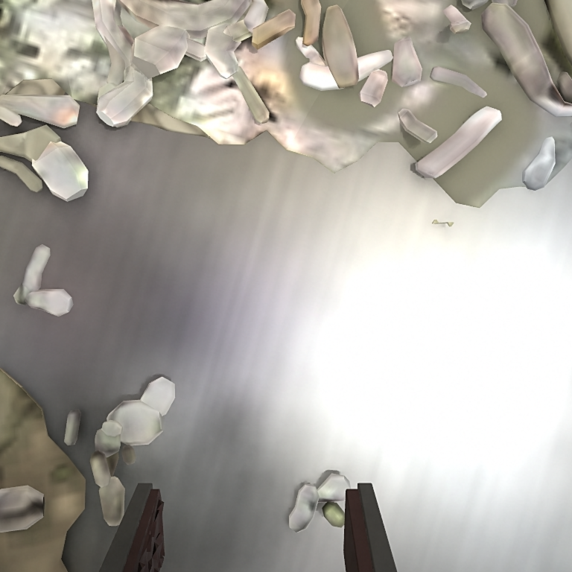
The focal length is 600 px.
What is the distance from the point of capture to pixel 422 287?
0.26 meters

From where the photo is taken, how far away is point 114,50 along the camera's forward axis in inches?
9.71

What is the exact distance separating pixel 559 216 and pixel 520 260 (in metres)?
0.03

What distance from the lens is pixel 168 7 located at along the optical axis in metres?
0.24

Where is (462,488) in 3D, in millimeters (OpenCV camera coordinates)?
(76, 87, 256)

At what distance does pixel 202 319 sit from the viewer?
0.25 metres

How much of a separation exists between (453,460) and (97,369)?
0.16m

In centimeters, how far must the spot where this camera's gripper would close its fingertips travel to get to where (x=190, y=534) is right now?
11.7

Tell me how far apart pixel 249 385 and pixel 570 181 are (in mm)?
165

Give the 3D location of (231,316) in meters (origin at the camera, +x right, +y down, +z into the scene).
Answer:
(-0.023, 0.013, 0.253)

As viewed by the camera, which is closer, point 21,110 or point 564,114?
point 21,110

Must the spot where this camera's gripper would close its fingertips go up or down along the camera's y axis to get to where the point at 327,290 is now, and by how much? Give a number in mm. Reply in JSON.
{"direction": "up", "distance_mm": 56}

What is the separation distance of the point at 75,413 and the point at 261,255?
0.10 metres

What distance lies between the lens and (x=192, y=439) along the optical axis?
0.25 m

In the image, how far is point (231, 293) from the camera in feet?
0.83

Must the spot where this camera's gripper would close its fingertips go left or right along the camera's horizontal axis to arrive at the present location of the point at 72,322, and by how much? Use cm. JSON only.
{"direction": "left", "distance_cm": 8.2}

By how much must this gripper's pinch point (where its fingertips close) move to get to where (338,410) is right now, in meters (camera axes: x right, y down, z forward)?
(0.030, -0.005, 0.106)

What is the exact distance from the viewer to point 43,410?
249mm

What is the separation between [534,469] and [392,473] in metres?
0.06

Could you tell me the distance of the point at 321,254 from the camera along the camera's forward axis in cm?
25.5

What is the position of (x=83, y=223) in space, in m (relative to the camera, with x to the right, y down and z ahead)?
(-0.085, -0.026, 0.251)

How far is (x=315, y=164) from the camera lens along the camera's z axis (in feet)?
0.84

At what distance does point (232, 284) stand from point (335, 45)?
10.8 centimetres
